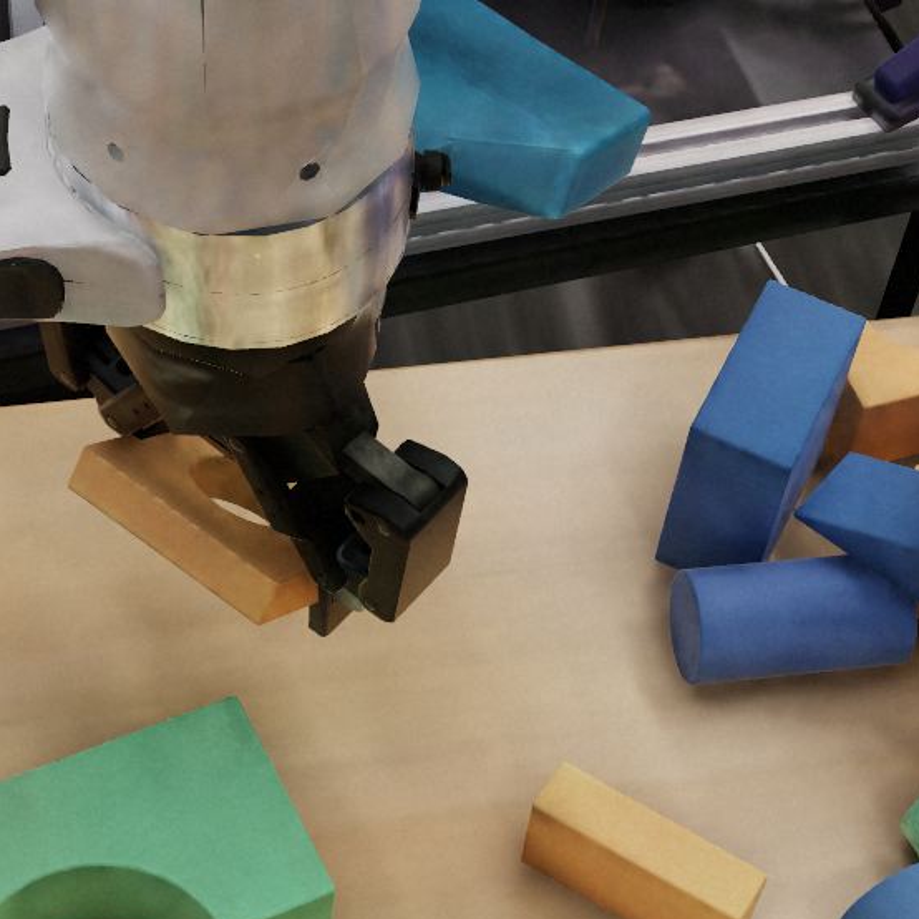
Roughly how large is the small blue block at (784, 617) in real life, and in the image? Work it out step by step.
Real span ≈ 8.3 cm
Edges: (670, 629), (916, 604)
Apparent span = sqrt((916 - 670)^2 + (629 - 604)^2) = 247 px
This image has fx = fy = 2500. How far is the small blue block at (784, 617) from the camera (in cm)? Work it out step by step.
Depth = focal length * real span / apparent span = 2500 * 8.3 / 247 = 84.0 cm
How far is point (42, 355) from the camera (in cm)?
94.8
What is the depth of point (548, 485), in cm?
88.7
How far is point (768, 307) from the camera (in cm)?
84.5
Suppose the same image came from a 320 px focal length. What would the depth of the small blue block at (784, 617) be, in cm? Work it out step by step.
Depth = focal length * real span / apparent span = 320 * 8.3 / 247 = 10.8 cm
